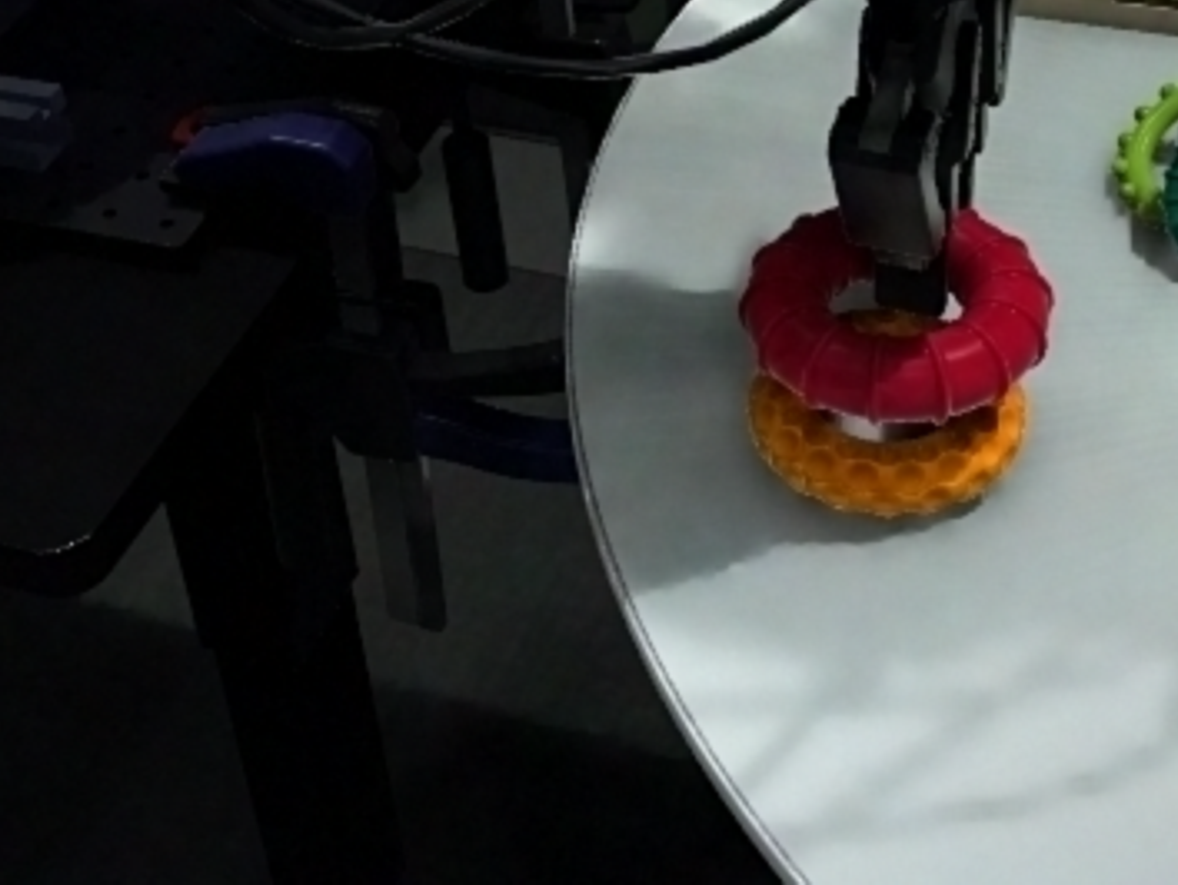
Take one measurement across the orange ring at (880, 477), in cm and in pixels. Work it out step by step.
Physical size ≈ 8.2 cm
Edge pixels: (752, 439), (1014, 452)
Apparent size = sqrt((1014 - 752)^2 + (452 - 439)^2) = 262 px
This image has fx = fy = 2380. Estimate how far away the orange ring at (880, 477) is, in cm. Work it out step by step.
Depth = focal length * physical size / apparent size = 2380 * 8.2 / 262 = 74.5 cm
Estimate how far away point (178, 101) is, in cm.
97.4
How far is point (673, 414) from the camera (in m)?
0.789
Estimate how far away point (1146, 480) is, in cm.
74.9
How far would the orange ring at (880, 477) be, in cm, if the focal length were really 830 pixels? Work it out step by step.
Depth = focal length * physical size / apparent size = 830 * 8.2 / 262 = 26.0 cm
